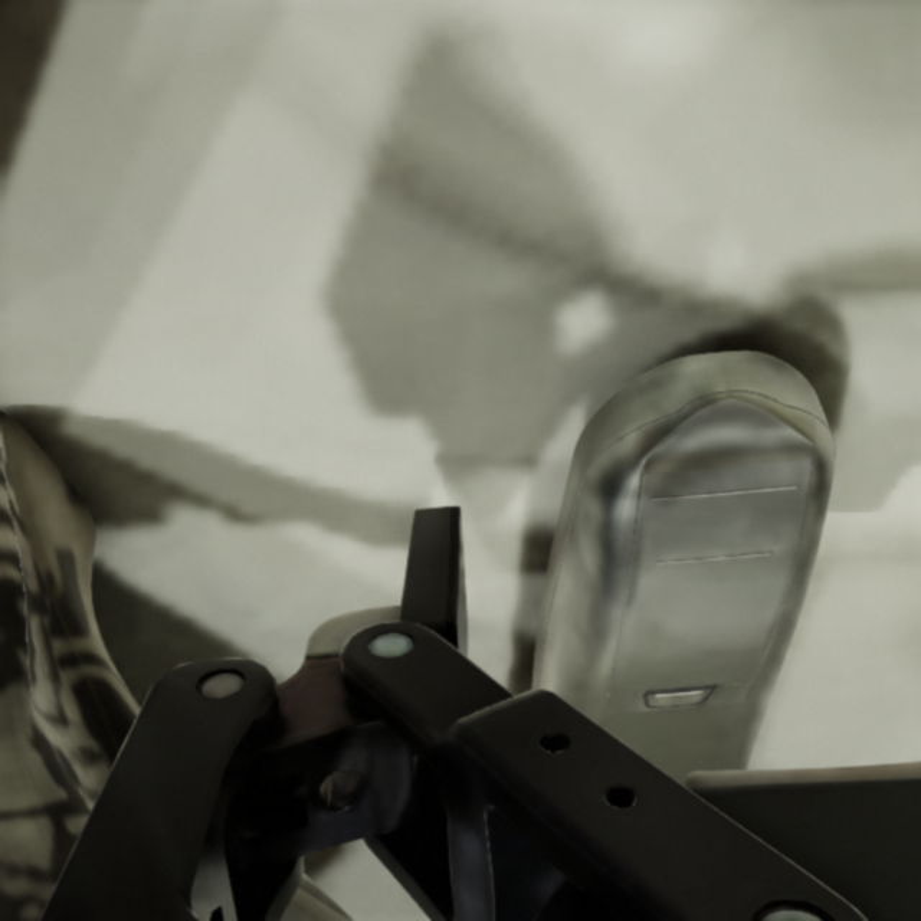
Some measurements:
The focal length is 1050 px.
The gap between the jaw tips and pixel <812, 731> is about 10 cm.
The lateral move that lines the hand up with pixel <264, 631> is 7 cm left.
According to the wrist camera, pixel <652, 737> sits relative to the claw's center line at 5 cm down.
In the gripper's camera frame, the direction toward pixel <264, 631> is down.
